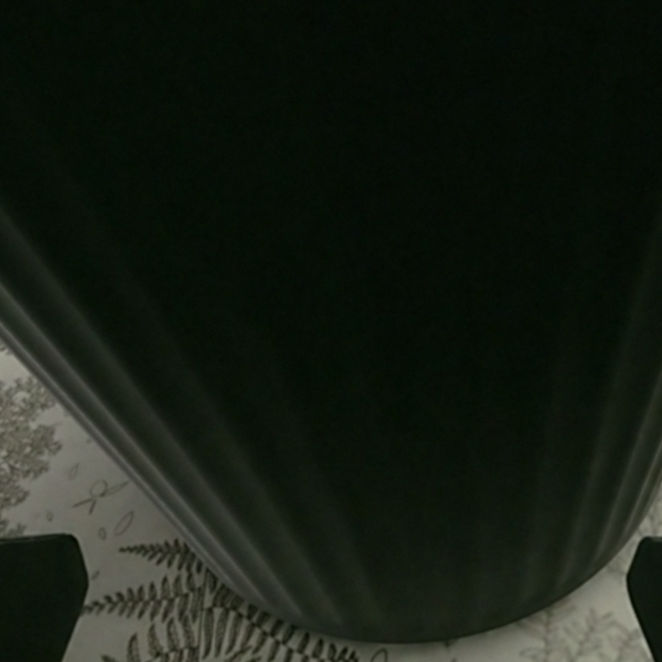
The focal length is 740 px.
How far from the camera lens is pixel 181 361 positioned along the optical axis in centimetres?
11.2

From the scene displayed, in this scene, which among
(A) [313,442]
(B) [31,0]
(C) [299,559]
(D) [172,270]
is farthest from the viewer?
(C) [299,559]

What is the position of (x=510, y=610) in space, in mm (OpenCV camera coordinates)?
(50, 78, 198)

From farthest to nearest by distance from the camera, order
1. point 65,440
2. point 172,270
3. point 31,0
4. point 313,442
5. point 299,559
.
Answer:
point 65,440, point 299,559, point 313,442, point 172,270, point 31,0

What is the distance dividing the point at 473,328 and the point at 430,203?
0.024m

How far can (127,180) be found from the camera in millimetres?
84

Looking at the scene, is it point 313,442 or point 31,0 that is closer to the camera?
point 31,0

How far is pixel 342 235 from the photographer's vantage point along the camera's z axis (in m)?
0.088

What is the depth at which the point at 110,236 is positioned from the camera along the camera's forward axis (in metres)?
0.092

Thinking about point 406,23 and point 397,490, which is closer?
point 406,23

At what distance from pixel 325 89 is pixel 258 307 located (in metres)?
0.033

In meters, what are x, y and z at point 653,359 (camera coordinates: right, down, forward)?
(0.058, 0.005, 0.131)

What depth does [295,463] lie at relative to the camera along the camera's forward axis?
13.2 centimetres

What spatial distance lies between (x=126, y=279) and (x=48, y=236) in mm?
11

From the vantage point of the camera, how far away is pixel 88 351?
0.120 m

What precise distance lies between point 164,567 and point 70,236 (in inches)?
7.01

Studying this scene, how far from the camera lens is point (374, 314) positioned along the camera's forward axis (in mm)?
99

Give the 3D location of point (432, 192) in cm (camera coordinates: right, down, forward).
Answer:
(1.2, -1.6, 8.5)

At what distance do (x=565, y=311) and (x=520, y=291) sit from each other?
0.40 inches

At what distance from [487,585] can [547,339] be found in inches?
3.77

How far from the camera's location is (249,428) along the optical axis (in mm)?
124

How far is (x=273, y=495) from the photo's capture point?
14.3 cm

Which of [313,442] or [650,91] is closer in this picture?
[650,91]
